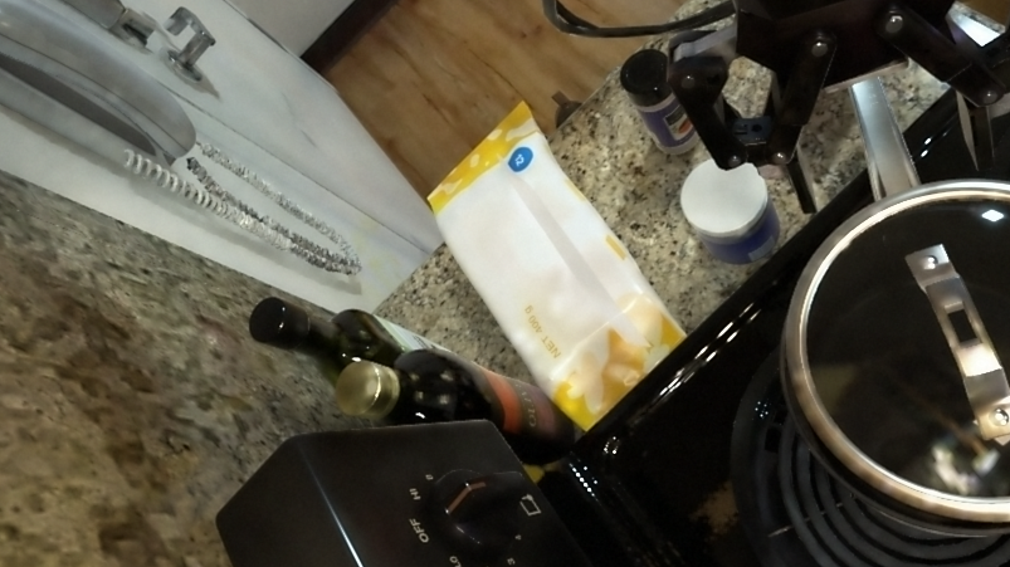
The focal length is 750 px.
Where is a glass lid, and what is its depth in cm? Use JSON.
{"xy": [946, 322], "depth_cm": 36.0}
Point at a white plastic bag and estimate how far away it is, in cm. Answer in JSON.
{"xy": [600, 298], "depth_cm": 60.1}
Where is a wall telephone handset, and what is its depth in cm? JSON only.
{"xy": [122, 88], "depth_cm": 60.0}
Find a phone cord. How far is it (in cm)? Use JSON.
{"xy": [206, 201], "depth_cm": 67.6}
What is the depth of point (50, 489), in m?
0.313
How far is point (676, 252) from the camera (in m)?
0.673
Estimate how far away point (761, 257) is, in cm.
63.3
